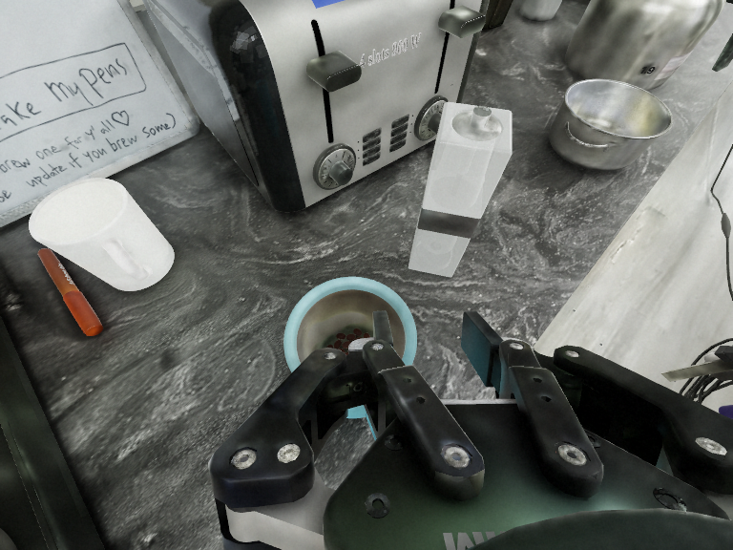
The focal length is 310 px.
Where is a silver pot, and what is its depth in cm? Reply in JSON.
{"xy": [614, 114], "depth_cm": 42.4}
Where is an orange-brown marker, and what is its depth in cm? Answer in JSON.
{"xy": [62, 277], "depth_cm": 30.0}
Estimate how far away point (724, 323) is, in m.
1.221
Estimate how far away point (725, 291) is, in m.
1.292
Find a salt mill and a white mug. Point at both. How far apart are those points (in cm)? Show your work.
Salt mill: pixel (463, 163), depth ~ 20.1 cm
White mug: pixel (63, 221), depth ~ 27.1 cm
Difference across the image ~ 32.7 cm
Depth difference = 27.1 - 20.1 = 7.0 cm
Total distance = sqrt(difference across the image**2 + depth difference**2) = sqrt(32.7**2 + 7.0**2) = 33.4 cm
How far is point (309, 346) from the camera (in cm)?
23.9
